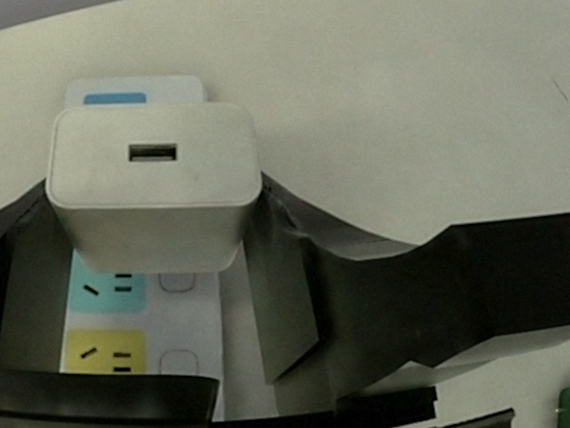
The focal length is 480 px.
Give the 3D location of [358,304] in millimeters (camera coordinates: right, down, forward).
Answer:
(11, 13, 69)

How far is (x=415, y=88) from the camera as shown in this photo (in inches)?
12.75

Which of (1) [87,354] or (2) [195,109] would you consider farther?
(1) [87,354]

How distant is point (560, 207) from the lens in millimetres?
311

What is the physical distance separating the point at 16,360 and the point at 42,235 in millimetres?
32

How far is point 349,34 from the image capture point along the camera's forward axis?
333 mm

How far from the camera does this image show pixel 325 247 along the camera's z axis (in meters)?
0.084

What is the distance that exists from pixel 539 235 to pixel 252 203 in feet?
0.270

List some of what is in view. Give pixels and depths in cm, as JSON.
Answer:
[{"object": "white charger plug", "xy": [166, 174], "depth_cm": 11.5}]

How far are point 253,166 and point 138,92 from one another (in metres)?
0.148

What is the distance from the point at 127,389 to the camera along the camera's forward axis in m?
0.031

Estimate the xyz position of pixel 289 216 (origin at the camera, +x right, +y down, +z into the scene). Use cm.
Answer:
(0.1, 0.1, 10.5)

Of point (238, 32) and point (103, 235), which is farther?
point (238, 32)

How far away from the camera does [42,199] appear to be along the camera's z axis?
106mm

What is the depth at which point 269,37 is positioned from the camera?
31.6 centimetres

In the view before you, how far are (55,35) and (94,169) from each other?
0.231 metres

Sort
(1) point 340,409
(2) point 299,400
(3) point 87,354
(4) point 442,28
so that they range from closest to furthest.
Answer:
(1) point 340,409
(2) point 299,400
(3) point 87,354
(4) point 442,28

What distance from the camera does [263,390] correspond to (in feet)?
0.737
